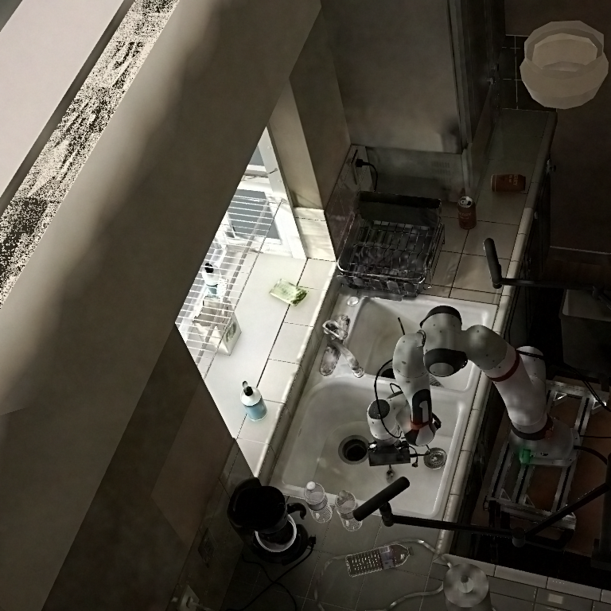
(1) Where along the depth axis is the plastic bottle near [379, 556], counting from the camera (feet)? Return JSON.
Solution: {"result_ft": 9.7}
(2) distance camera the rust brown soda can near [464, 212]
Give it in feet. Return JSON.
Solution: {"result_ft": 11.8}
(3) Do you think the black coffee maker near [248, 504] or the faucet near [332, 352] is closer to the camera? Return JSON.
Solution: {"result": "black coffee maker"}
(4) What's the distance from my viewpoint to pixel [413, 220] (feet)? Return JSON.
Solution: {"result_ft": 12.0}
(5) From where this photo was taken, how far away is pixel [395, 280] (feet)? Return JSON.
Solution: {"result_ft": 11.6}
(6) Find out if pixel [507, 378] is farther than 20 ft from the camera
Return JSON.
Solution: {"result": false}
(7) Is the camera more than 30 ft away from pixel [538, 254]? Return JSON.
Solution: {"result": false}
(8) what depth is pixel [414, 426] at
Give it in feet. Return JSON.
Solution: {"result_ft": 10.1}
